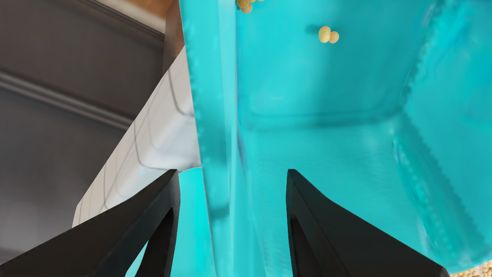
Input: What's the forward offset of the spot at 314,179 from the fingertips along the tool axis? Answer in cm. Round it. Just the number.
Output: 8
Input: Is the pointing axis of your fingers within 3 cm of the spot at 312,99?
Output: No.
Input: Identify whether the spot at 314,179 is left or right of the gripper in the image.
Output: right
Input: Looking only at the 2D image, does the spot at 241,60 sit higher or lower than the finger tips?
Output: Higher.
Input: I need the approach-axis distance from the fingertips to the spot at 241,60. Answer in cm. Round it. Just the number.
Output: 9
